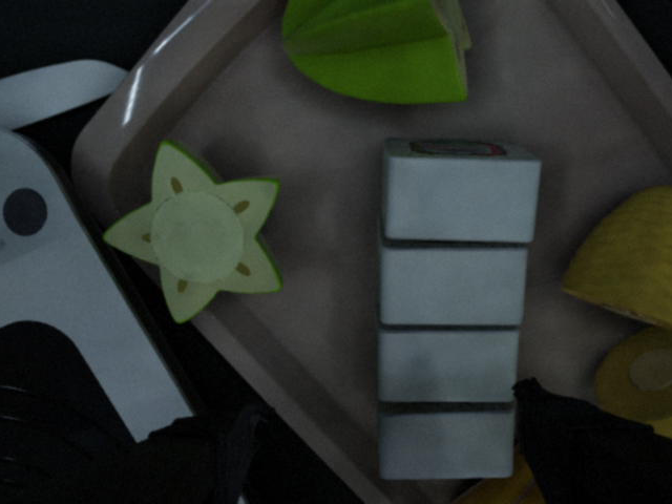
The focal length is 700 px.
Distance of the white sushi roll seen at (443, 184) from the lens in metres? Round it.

0.17 m

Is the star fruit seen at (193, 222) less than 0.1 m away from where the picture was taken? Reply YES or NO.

NO

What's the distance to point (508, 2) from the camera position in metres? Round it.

0.19 m

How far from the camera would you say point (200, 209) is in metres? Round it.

0.18 m

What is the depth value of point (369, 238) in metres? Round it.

0.22 m

